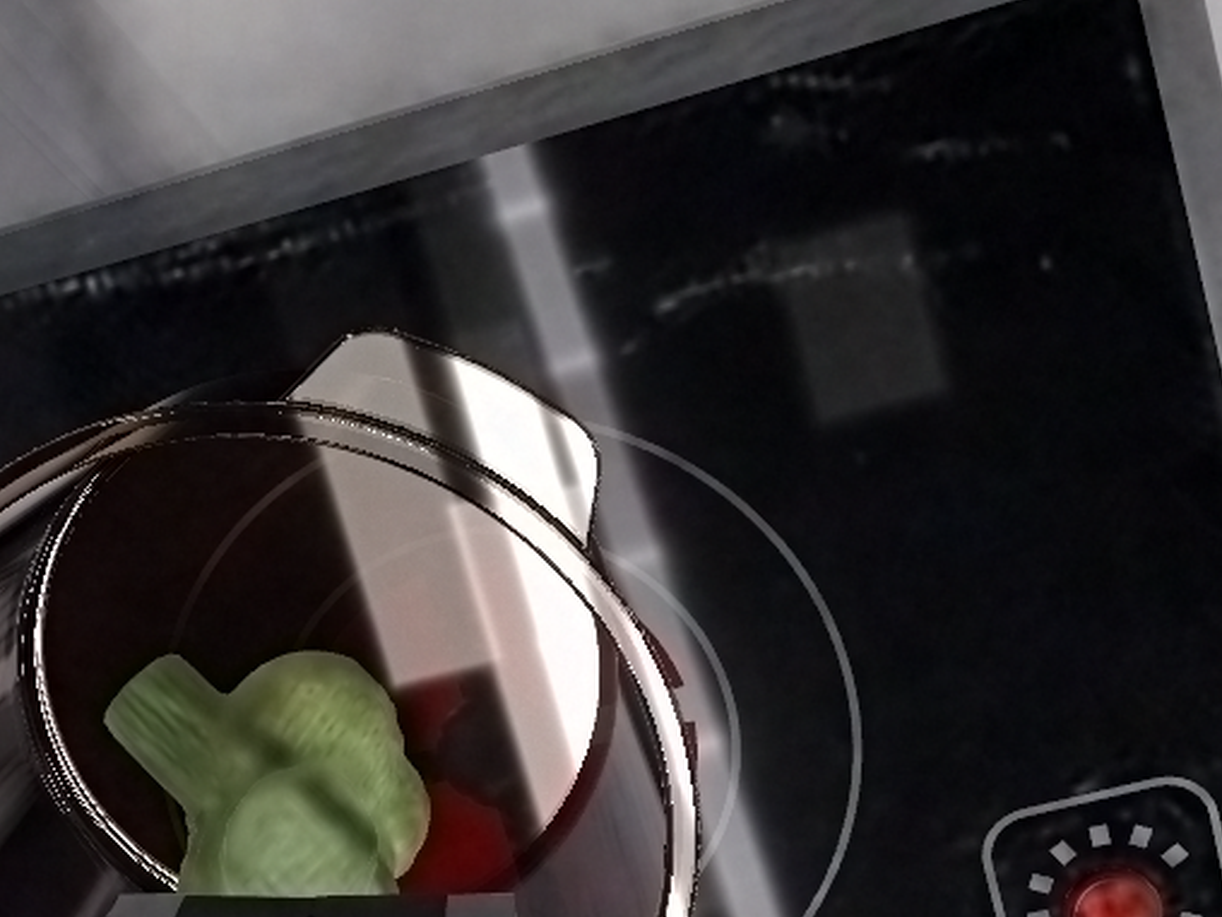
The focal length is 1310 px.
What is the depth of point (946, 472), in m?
0.159
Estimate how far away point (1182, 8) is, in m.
0.147
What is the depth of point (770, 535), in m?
0.161
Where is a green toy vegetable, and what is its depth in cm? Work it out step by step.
Location: (285, 783)
Edge pixels: (154, 777), (418, 772)
Size in pixels = √((418 − 154)² + (777 − 772)²) = 264 px
Physical size ≈ 3.1 cm
Depth = focal length × physical size / size in pixels = 1310 × 3.1 / 264 = 15.4 cm
